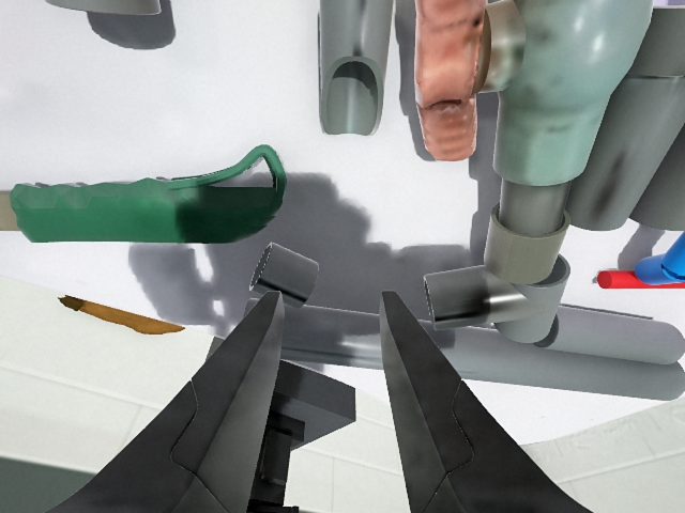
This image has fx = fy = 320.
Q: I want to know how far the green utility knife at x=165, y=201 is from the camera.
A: roughly 14.1 cm
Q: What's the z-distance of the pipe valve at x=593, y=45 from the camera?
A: roughly 8.4 cm
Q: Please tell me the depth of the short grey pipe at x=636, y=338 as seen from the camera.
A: roughly 19.7 cm
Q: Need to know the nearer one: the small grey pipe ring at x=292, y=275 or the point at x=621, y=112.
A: the point at x=621, y=112
